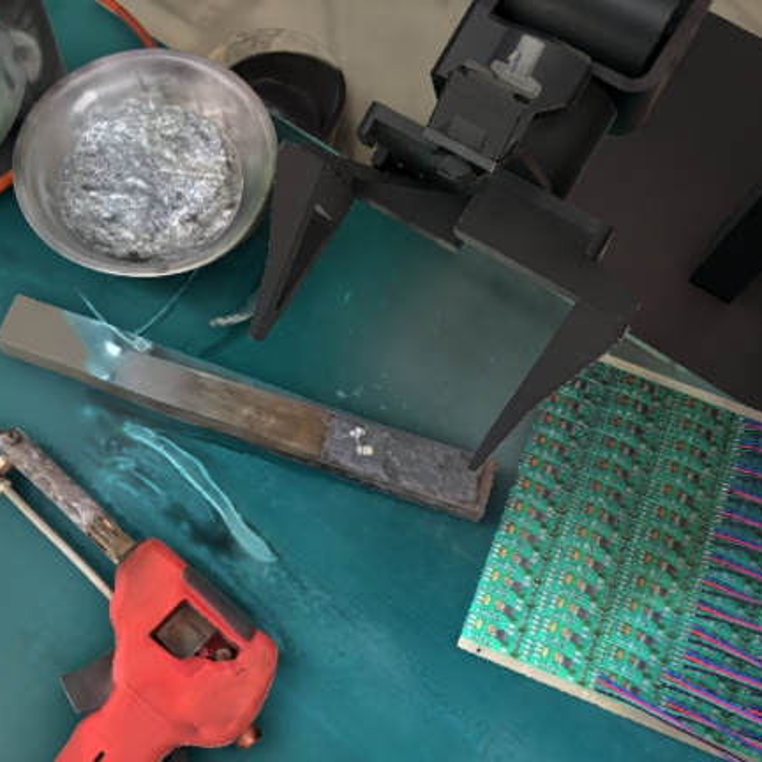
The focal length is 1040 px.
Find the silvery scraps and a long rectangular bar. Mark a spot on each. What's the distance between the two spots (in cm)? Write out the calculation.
Silvery scraps: at (191, 187), depth ≈ 54.8 cm
Long rectangular bar: at (194, 378), depth ≈ 50.5 cm
Difference across the image ≈ 10.1 cm
Depth difference = 54.8 - 50.5 = 4.3 cm
Distance = √(difference across the image² + depth difference²) = √(10.1² + 4.3²) = 11.0 cm
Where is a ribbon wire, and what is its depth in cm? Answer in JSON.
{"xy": [674, 724], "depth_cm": 46.5}
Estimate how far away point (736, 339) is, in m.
1.098
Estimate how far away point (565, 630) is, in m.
0.482
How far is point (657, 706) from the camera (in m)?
0.472
